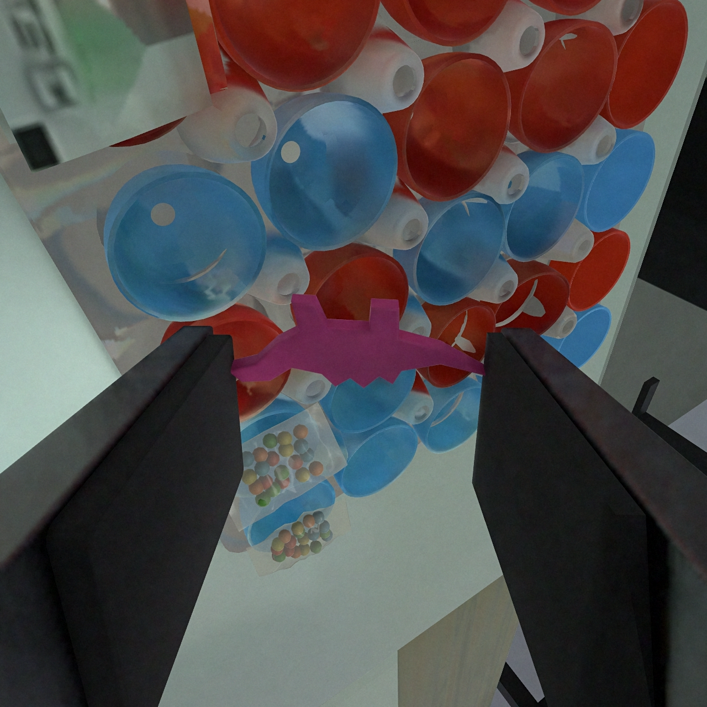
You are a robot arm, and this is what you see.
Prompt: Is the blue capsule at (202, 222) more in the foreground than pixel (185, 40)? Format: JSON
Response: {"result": false}

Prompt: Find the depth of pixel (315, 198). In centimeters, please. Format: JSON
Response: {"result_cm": 12.1}

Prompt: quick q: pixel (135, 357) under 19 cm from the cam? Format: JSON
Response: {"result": true}

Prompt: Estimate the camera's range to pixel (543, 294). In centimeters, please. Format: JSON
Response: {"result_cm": 18.0}

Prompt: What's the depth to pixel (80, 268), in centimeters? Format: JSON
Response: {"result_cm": 9.7}

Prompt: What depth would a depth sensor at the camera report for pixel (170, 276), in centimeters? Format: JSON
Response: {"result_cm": 11.0}

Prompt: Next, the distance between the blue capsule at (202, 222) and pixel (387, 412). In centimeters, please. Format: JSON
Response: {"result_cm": 7.7}

